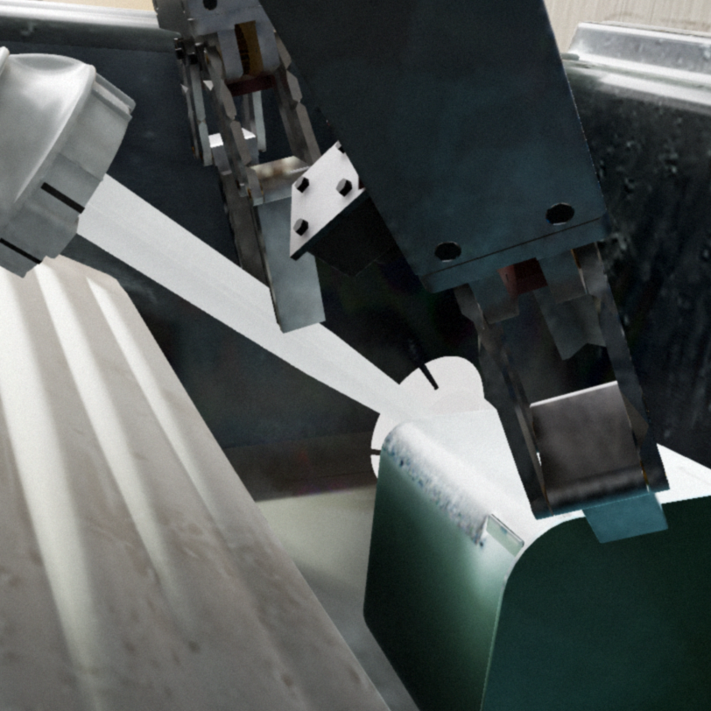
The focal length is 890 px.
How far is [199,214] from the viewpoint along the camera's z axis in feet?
1.584

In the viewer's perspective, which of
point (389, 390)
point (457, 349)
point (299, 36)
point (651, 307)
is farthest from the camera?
point (457, 349)

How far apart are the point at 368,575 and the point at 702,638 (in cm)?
14.3

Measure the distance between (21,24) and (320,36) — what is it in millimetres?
345

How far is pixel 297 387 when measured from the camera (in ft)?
1.724

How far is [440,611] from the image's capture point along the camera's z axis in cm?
33.6

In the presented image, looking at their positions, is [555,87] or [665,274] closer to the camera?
[555,87]

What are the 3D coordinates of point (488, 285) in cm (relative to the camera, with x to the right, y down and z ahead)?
(2.8, -1.5, 18.9)

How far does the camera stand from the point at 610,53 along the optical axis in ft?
1.846

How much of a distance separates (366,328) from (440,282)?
1.157 feet

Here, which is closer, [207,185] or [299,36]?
[299,36]

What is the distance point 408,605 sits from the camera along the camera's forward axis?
1.192 feet

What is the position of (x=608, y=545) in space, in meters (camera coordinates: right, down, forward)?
(0.087, 0.065, 0.303)

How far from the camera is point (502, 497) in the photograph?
314mm

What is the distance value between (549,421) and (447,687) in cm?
15.9

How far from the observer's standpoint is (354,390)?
0.464 m

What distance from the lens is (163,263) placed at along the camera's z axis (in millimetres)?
402

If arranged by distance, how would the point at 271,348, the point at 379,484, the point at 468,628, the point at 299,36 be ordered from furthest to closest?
the point at 271,348 > the point at 379,484 > the point at 468,628 > the point at 299,36

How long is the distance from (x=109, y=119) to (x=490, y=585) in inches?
8.93

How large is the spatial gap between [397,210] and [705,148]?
1.182 feet

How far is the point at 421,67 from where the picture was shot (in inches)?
5.80

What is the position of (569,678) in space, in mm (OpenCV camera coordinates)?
(77, 116, 319)

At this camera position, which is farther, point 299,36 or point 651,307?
point 651,307
